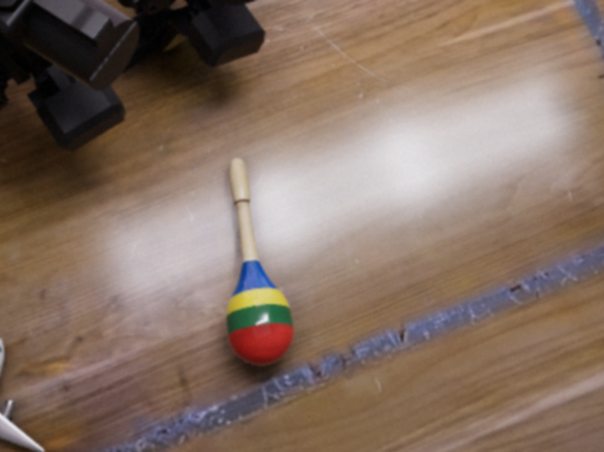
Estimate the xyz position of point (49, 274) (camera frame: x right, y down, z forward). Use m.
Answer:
(-0.226, 0.044, 0.763)

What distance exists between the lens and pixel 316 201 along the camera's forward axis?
2.596 feet

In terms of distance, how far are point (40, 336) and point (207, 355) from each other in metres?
0.147

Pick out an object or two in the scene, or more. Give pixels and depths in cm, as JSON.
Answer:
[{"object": "maraca", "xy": [247, 314], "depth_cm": 70.8}]

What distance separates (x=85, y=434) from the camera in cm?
73.2

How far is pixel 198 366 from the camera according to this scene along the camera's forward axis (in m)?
0.750

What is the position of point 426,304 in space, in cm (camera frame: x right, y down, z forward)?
(11.2, 7.1, 77.3)

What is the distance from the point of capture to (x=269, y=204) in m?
0.788

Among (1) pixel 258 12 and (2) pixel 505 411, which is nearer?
(2) pixel 505 411

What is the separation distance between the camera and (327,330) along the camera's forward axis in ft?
2.503

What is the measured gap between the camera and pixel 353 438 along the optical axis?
2.434ft

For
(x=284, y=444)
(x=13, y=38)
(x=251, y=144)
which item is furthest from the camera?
(x=251, y=144)

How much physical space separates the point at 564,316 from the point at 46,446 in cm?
47.0

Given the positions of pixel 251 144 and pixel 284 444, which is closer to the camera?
pixel 284 444

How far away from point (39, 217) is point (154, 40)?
0.196 meters

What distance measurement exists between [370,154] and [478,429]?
0.267 m

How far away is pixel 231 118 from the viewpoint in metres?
0.807

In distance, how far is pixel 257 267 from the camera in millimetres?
742
